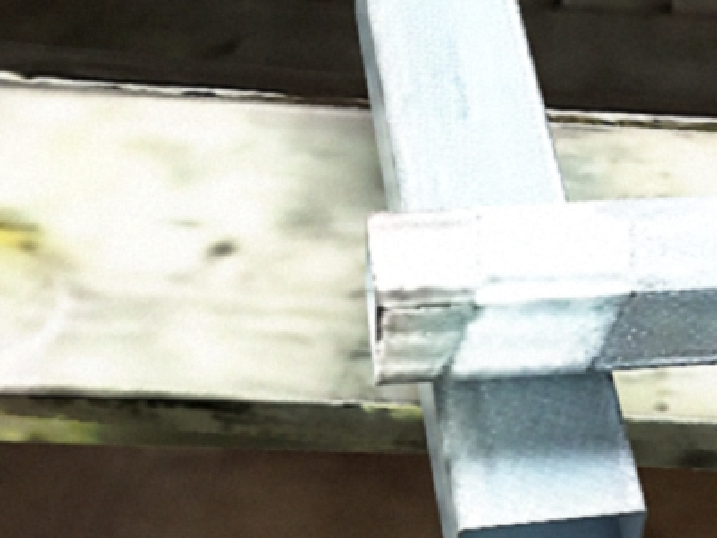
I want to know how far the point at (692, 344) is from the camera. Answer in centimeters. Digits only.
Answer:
73.0
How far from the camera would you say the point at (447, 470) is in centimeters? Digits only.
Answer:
71.0
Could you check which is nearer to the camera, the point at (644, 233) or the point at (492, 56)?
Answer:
point at (644, 233)
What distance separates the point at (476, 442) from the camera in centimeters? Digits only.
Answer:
71.7
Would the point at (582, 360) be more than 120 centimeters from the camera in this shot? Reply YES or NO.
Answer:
NO
